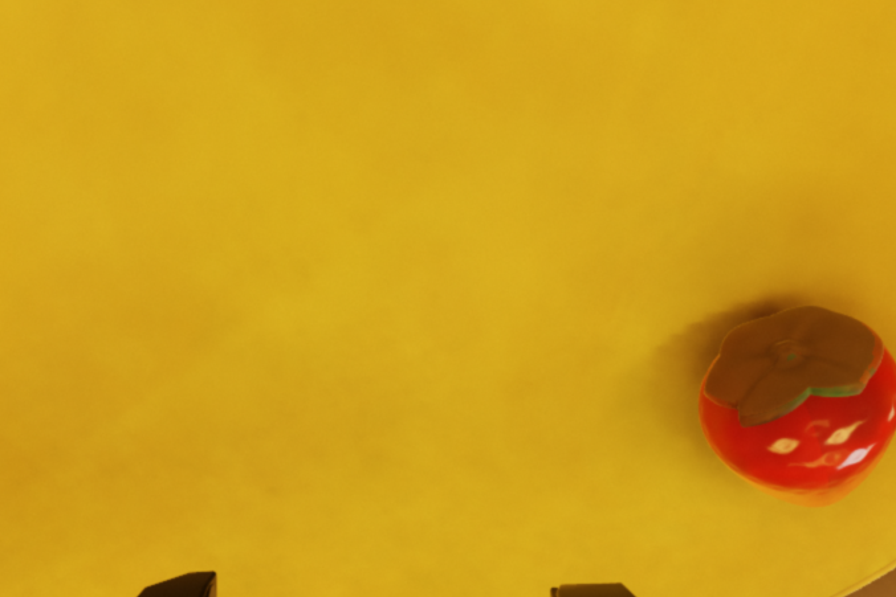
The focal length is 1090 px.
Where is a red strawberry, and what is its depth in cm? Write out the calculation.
Pixel: (757, 399)
Opposite edges: (758, 488), (845, 313)
Size in the image = sqrt((845 - 758)^2 + (488 - 313)^2) = 195 px
True size: about 4.1 cm
Distance = focal length * true size / size in the image = 1090 * 4.1 / 195 = 22.9 cm
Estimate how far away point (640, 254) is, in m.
0.246
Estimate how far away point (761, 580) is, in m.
0.280
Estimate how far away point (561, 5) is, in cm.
22.5
